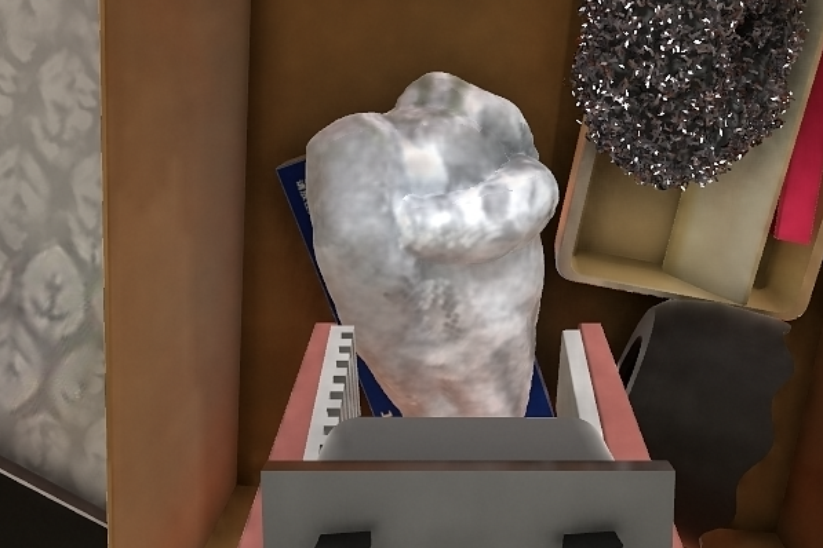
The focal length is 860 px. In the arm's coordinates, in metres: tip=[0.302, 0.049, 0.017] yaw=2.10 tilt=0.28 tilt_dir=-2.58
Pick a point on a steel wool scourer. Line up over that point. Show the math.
Steel wool scourer: pixel (688, 70)
Spot straight below the gripper: (458, 286)
Offset right in the image ≈ 0.050 m
Offset up in the image ≈ 0.051 m
Image right, in the arm's axes = (cos(yaw), sin(yaw)) = (cos(2.10), sin(2.10)) = (-0.505, 0.863)
Image up, in the arm's axes = (-sin(yaw), cos(yaw)) = (-0.863, -0.505)
Move = offset right × image right + offset up × image up = 0.050 × (-0.505, 0.863) + 0.051 × (-0.863, -0.505) = (-0.069, 0.017) m
Target = tip + move = (0.302, 0.049) + (-0.069, 0.017) = (0.233, 0.066) m
Length of the move = √((-0.069)² + 0.017²) = 0.071 m
Lined up to begin with (within 0.02 m)? 0.071 ≥ 0.02, so no
